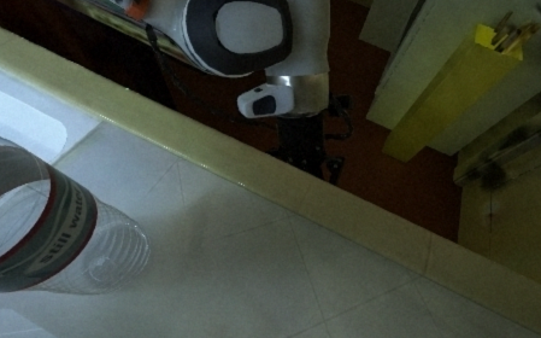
The depth offset of the point at 178,234 relative to the clear container seen at 60,233 is 121 mm.
In the real scene, the clear container seen at 60,233 and the point at 405,196 are separated by 1487 mm, point to point.
Of the point at 498,245 and the point at 141,313, nearest the camera position is the point at 141,313.
Between the point at 405,196 and the point at 136,65, the one that comes first in depth is the point at 136,65.
The distance between the lens and the point at 293,308 is 227 mm.
Along the camera's viewing axis, the point at 304,273 is 243 mm out.
The point at 136,65 and the point at 293,308 sit about 787 mm from each other.
distance from the point at 141,313 to the point at 498,245 is roughly 1345 mm
